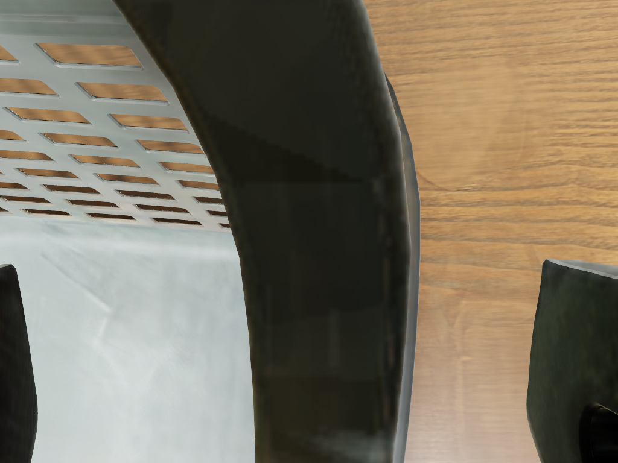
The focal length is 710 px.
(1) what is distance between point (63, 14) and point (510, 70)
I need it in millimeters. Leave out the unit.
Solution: 301
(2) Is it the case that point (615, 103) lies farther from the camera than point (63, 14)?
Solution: Yes
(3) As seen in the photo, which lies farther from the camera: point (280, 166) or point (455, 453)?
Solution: point (455, 453)
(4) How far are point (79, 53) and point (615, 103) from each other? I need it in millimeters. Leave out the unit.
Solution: 321
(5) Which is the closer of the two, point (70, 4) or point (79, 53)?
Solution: point (70, 4)
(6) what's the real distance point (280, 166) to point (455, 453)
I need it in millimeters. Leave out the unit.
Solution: 350
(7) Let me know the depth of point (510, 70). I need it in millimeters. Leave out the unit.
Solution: 407
